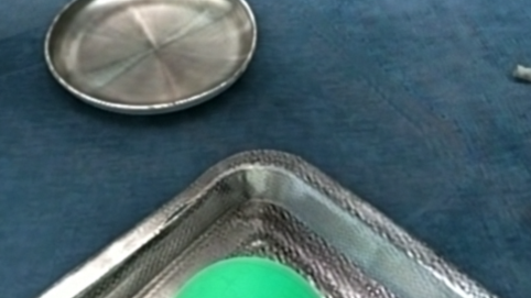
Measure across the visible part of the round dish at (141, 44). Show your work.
Real span ≈ 13.6 cm
Edge pixels: (45, 43), (255, 43)
Span in pixels = 255 − 45 = 210 px
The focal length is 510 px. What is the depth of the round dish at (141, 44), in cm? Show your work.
Distance from the camera = focal length × real span ÷ span in pixels = 510 × 13.6 ÷ 210 = 33.0 cm
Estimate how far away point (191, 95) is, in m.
0.309
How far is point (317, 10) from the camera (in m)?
0.373
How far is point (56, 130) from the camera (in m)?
0.293
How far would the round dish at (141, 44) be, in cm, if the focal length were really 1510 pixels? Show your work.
Distance from the camera = focal length × real span ÷ span in pixels = 1510 × 13.6 ÷ 210 = 97.8 cm
